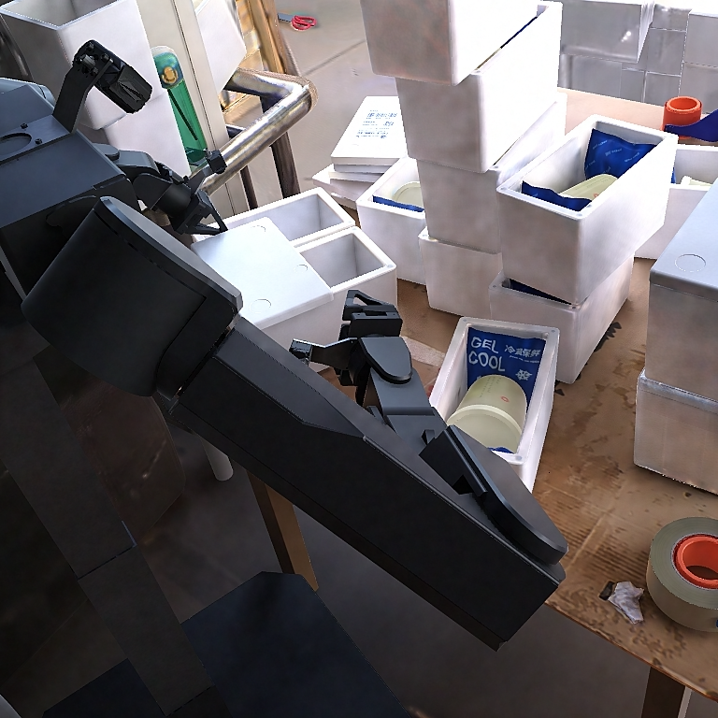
Tell me if the surface at x=659, y=354 is nearer to the camera than 150 cm. Write 1 for yes and 0 for no.
1
For my depth test, please say which of the surface at x=7, y=374 and the surface at x=469, y=148 is the farther object.
the surface at x=469, y=148
What's the distance to the surface at x=48, y=97 from the camera position?
~90.8 cm
In this picture, how far from the camera is the surface at x=463, y=351?
~121.8 cm
Need depth of the surface at x=224, y=390 from the camera.
~61.9 cm
What's the z-distance of the surface at x=451, y=193 from the camera?
~131.0 cm
what's the real distance the surface at x=451, y=193 to the surface at x=7, y=374
~76.0 cm
